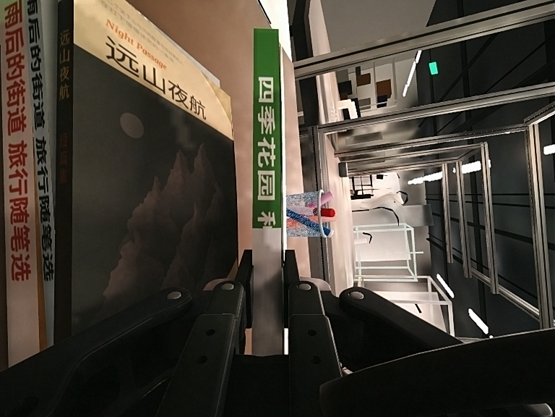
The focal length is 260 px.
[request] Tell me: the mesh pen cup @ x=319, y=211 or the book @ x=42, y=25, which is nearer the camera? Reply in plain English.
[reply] The book is nearer.
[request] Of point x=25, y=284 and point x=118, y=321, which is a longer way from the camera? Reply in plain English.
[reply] Point x=25, y=284 sits farther back.
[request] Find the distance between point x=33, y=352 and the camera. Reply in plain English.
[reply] Roughly 4.9 inches.
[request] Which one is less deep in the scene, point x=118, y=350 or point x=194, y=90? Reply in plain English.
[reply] Point x=118, y=350 is closer.
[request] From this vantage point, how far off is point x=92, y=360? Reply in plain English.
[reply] Roughly 2.7 inches from the viewpoint.
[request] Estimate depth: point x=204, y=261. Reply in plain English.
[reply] About 8.3 inches.
